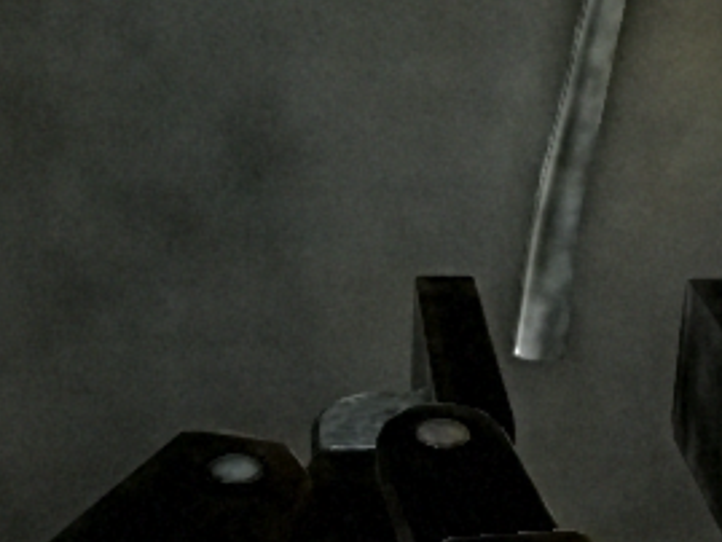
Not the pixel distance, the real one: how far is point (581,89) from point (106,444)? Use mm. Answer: 127 millimeters
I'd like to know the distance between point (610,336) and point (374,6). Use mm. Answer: 90 millimeters
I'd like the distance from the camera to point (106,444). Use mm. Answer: 307 millimeters
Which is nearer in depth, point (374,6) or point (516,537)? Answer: Point (516,537)
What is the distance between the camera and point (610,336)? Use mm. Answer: 311 millimeters
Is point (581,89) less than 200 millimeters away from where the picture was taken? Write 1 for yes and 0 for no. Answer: 0
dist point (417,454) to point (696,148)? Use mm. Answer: 193 millimeters
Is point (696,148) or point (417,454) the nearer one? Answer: Point (417,454)
